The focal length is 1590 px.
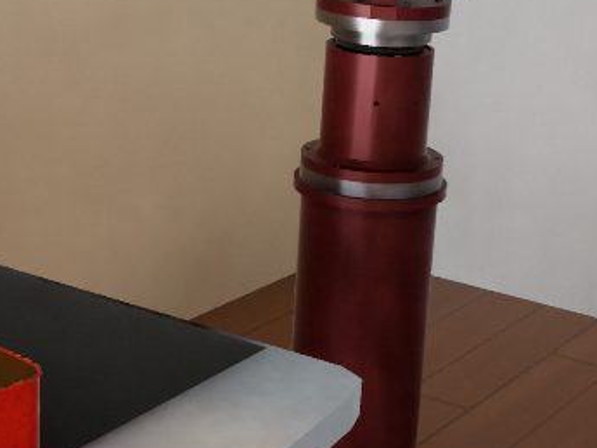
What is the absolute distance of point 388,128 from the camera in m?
1.44

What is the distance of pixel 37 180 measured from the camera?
2629 mm

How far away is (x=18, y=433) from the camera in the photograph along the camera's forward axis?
874 mm

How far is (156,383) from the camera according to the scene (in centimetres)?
101.6

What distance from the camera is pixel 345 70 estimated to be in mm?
1431

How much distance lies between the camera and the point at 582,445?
2.63m

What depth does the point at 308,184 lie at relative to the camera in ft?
4.82

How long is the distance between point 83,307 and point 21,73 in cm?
146.3

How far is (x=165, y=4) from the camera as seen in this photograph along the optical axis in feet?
9.24

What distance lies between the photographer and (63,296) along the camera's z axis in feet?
3.80

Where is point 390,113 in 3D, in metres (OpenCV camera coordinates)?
(0.083, -0.100, 1.431)

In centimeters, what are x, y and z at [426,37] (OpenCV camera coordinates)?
(11.6, -16.9, 143.6)

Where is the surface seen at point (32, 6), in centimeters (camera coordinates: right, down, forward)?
(-41.9, -34.3, 253.0)
